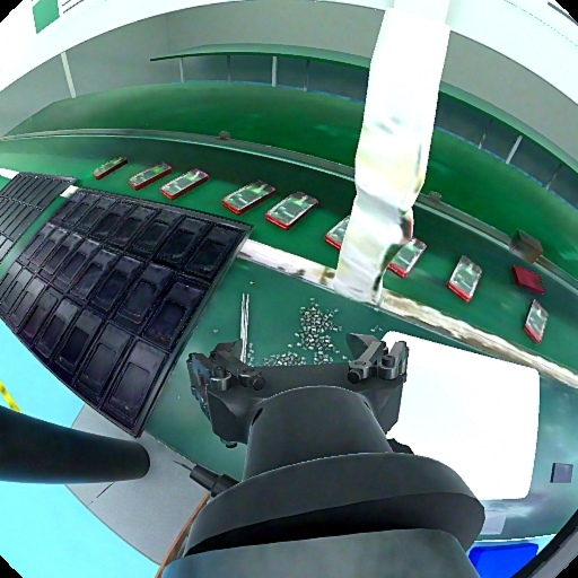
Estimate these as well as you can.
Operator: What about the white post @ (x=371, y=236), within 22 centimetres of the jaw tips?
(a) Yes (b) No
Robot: a
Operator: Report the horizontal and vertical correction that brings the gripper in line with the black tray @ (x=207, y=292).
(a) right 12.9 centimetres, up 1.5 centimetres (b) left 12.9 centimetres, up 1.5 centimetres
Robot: b
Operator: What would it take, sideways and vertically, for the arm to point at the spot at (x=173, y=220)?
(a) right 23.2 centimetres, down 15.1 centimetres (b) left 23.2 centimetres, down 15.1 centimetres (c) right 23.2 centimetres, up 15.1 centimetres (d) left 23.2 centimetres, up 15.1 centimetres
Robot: d
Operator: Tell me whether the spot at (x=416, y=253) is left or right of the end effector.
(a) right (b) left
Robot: a
